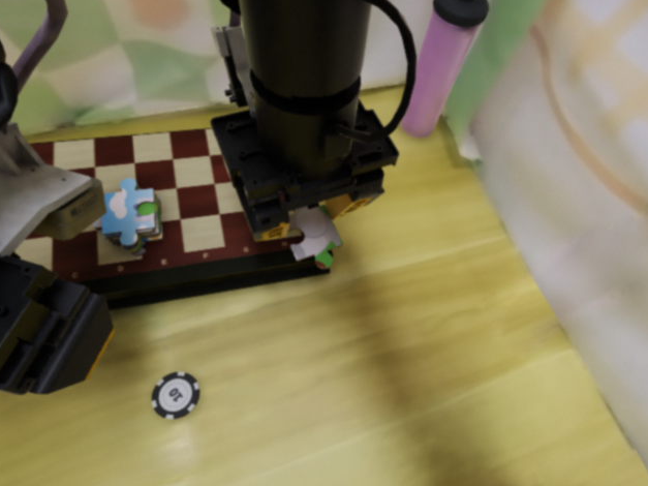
What's the z-distance of the round chip at <180, 397> from the camera? No need to be exact. Answer in a sentence.
=> The round chip at <180, 397> sits about 35 centimeters away.
I need the width of the round chip at <180, 397>. No need to be exact. Tell me briefly.
=> Roughly 4 centimeters.
